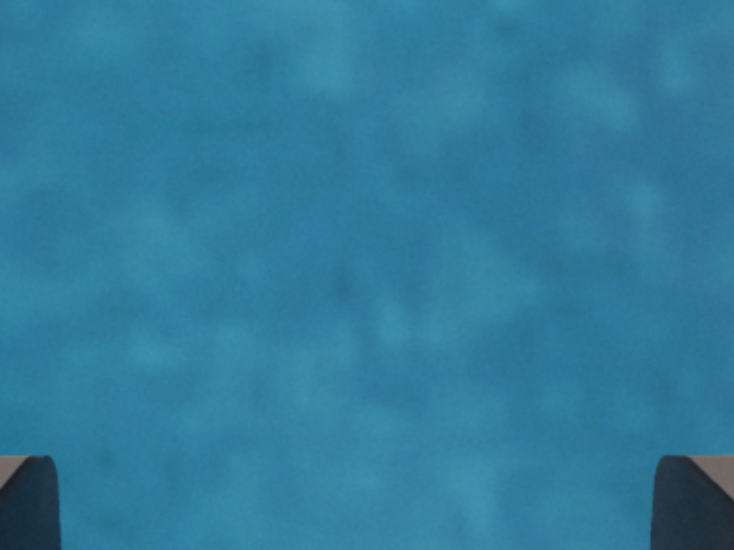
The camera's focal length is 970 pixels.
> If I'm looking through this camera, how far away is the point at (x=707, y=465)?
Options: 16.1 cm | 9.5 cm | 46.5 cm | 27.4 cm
9.5 cm
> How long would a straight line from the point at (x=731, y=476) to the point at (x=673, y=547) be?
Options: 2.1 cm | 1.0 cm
1.0 cm
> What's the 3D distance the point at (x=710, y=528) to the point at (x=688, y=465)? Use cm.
0.8 cm.
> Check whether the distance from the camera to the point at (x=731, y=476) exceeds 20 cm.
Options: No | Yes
No
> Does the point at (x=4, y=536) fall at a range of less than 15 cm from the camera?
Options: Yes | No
Yes
